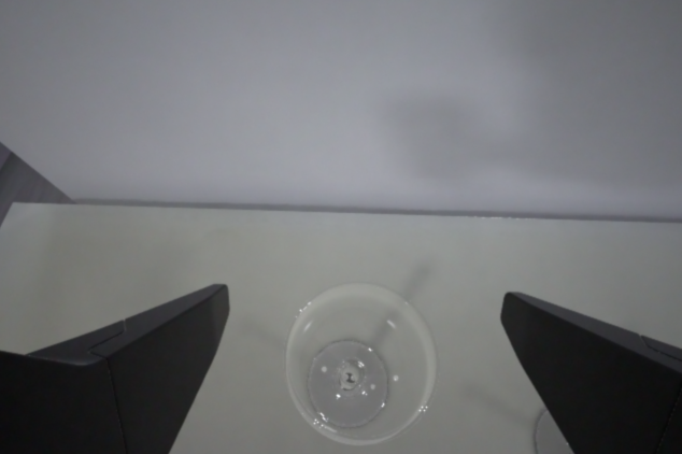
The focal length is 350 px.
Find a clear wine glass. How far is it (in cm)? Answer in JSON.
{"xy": [347, 349], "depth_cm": 17.8}
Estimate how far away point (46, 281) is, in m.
0.275
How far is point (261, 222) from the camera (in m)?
0.295
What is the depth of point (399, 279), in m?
0.270
